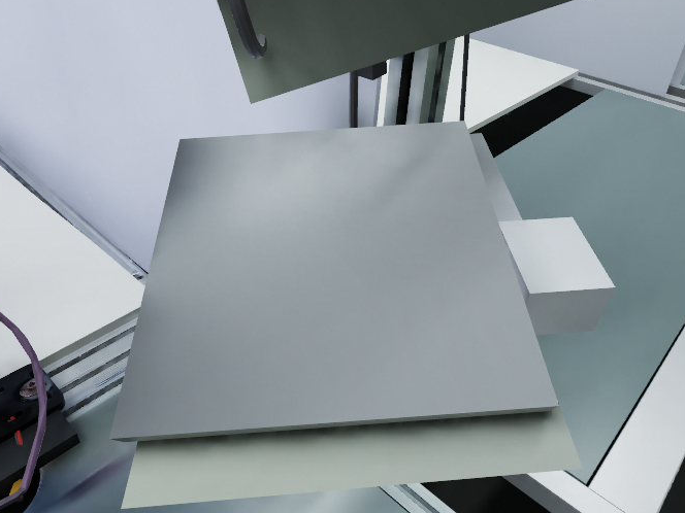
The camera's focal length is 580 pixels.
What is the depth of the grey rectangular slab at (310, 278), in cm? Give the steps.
Actual size ≈ 13.0 cm
Edge pixels: (144, 291), (512, 264)
Size in pixels = √((512 - 144)² + (291 - 264)²) = 369 px
Distance = focal length · actual size / size in pixels = 580 · 13.0 / 369 = 20.4 cm
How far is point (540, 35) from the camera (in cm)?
159.6
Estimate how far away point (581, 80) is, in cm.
151.3
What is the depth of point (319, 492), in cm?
53.9
